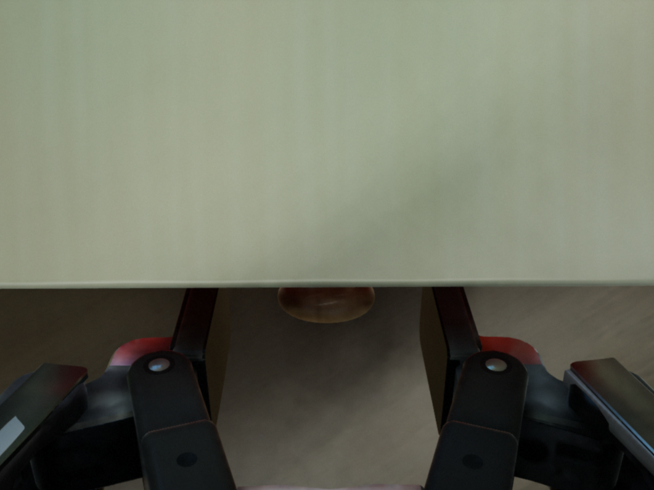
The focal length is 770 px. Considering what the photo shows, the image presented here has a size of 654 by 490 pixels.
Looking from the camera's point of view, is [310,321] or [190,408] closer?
[190,408]

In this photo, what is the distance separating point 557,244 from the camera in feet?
0.422

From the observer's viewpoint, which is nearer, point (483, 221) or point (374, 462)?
point (483, 221)

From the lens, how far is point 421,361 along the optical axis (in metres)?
0.241

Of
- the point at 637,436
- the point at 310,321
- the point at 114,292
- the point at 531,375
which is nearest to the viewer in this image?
the point at 637,436

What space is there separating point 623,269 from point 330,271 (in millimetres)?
49

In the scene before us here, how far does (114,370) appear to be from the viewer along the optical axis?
0.147 m

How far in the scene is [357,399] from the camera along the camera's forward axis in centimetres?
24.1

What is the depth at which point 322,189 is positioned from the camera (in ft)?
0.419

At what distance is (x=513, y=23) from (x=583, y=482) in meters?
0.082

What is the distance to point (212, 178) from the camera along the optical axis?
128mm

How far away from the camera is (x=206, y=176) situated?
0.128 m

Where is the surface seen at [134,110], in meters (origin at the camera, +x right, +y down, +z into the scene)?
(-0.032, -0.022, 0.127)

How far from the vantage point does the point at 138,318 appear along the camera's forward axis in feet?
0.786

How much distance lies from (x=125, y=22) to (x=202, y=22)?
0.013 metres

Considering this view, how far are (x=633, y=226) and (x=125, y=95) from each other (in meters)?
0.087

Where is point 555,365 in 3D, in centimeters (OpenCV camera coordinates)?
(7.2, 3.8, 24.1)

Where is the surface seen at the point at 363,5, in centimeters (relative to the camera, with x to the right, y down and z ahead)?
(0.6, -3.9, 12.6)

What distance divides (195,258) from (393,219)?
0.110 ft

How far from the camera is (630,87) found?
12.7 cm

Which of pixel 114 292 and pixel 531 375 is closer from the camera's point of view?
pixel 531 375

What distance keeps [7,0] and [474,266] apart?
0.089 meters

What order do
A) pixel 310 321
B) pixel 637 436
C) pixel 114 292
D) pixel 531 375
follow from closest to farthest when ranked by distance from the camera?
pixel 637 436 < pixel 531 375 < pixel 310 321 < pixel 114 292
